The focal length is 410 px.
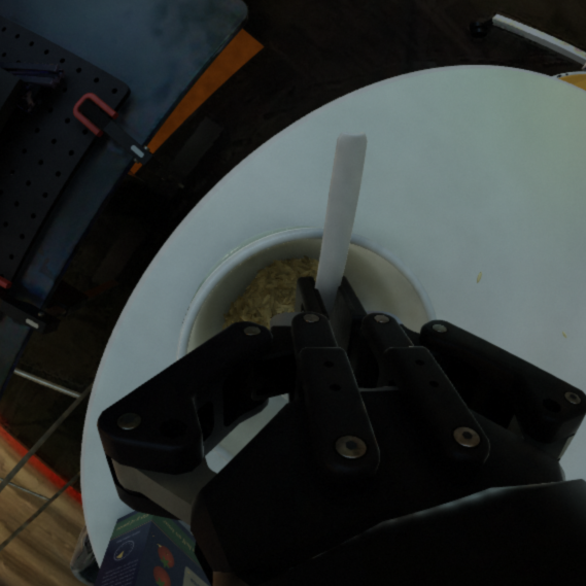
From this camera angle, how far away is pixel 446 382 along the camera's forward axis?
0.303 feet

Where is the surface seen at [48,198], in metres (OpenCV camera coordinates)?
(-0.248, -0.100, 0.362)

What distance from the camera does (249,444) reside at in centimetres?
8.2

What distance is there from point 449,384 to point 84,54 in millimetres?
460

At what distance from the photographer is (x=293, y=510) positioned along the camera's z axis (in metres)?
0.07

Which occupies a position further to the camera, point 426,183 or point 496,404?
point 426,183

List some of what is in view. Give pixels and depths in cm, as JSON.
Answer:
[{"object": "white spoon", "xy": [345, 200], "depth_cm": 12.8}]

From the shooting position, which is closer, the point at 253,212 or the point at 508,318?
the point at 253,212

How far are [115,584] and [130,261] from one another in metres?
1.16

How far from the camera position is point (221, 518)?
62 millimetres

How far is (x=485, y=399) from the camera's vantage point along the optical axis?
0.11 meters

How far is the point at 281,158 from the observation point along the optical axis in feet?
0.78

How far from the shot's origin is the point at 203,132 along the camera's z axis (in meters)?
1.20

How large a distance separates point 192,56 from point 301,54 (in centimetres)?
100.0

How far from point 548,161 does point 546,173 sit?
0.41 inches

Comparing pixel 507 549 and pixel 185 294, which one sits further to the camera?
pixel 185 294

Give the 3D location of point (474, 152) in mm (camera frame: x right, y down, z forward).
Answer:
(125, -96, 254)

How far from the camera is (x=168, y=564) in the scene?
0.22 meters
